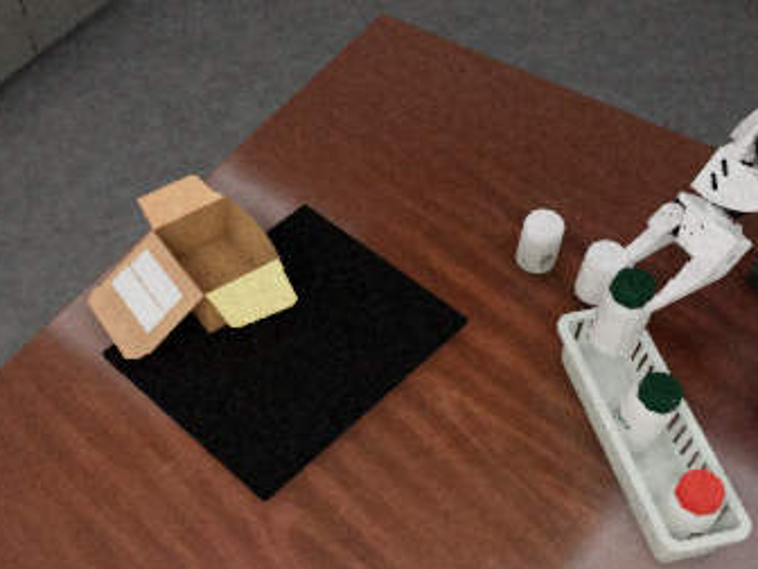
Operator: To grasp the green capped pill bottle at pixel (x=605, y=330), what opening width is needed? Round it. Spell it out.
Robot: Four centimetres
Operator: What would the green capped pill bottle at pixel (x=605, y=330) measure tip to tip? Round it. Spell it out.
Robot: Eight centimetres
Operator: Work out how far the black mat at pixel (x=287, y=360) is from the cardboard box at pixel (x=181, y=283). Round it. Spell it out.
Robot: Thirteen centimetres
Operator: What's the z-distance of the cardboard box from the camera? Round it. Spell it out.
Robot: One hundred centimetres
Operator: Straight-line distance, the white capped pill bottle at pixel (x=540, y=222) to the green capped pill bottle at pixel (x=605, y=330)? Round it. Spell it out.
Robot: Eighteen centimetres
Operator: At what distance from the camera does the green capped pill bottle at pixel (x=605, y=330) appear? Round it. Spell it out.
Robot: Ninety centimetres
